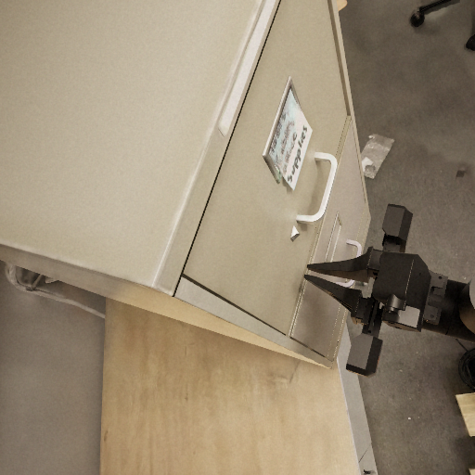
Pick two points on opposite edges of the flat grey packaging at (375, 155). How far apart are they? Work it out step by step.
True size ≈ 12.0 cm
Edge pixels: (363, 149), (384, 160)
Size in the image = √((384 − 363)² + (160 − 149)²) = 24 px
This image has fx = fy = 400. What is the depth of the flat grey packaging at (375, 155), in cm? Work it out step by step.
Distance = focal length × true size ÷ size in the image = 400 × 12.0 ÷ 24 = 200.0 cm
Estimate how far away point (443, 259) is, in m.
1.74
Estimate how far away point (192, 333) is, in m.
1.06
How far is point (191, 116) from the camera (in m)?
0.28
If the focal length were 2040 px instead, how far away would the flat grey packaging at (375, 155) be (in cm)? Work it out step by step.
Distance = focal length × true size ÷ size in the image = 2040 × 12.0 ÷ 24 = 1020.0 cm
